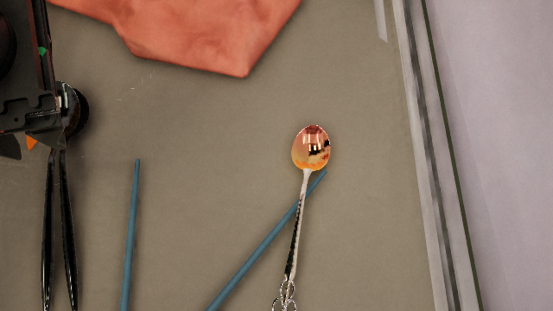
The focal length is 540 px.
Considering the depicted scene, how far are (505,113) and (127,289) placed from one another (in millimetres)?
308

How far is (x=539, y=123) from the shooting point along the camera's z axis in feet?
1.15

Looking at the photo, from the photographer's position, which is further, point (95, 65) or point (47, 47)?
point (95, 65)

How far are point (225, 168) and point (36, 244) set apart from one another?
15.8 centimetres

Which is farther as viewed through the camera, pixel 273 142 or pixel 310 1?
pixel 310 1

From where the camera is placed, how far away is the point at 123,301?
15.26 inches

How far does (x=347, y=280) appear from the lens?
39.9 cm

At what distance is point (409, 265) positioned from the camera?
0.40 metres

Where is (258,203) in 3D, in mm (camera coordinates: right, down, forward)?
(-14, 38, 435)

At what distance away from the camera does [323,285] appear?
0.40 meters

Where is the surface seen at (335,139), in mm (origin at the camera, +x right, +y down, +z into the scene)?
(51, -14, 467)

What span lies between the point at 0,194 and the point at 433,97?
0.41 meters

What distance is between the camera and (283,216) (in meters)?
0.42

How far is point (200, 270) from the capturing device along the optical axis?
0.41 m

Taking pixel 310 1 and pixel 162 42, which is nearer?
pixel 162 42

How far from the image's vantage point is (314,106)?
48.7 cm

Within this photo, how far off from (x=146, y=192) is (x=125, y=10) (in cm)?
19.6

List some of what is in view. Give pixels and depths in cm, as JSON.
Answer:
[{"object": "metallic spoon", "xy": [318, 152], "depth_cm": 45.7}, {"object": "black spoon", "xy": [49, 213], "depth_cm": 41.9}, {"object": "blue chopstick", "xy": [129, 269], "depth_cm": 40.2}]
